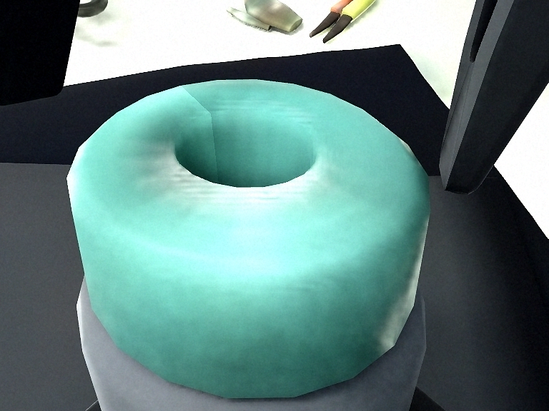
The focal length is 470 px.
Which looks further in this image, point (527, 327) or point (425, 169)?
point (425, 169)

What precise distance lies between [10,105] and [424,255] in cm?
32.4

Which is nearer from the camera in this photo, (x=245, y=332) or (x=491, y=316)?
(x=245, y=332)

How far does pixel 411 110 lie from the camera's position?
0.338 m

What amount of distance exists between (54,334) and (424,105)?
10.95 inches

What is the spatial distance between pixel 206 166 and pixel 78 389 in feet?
0.620

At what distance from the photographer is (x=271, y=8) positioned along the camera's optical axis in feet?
1.405

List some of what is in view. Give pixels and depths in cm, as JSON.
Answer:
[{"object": "small tapered clip", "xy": [289, 21], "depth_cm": 41.6}]

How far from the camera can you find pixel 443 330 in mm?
226

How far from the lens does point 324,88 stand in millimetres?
354

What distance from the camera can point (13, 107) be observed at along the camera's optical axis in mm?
366

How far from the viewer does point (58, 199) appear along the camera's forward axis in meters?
0.275

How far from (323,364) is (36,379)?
8.26 inches

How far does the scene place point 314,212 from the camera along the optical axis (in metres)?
0.040

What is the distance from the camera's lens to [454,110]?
0.205ft

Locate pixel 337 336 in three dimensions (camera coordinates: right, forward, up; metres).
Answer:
(0.005, 0.041, -0.011)

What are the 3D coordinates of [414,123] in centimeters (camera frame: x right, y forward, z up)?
(9.7, 32.9, 5.7)

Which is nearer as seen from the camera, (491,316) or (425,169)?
(491,316)
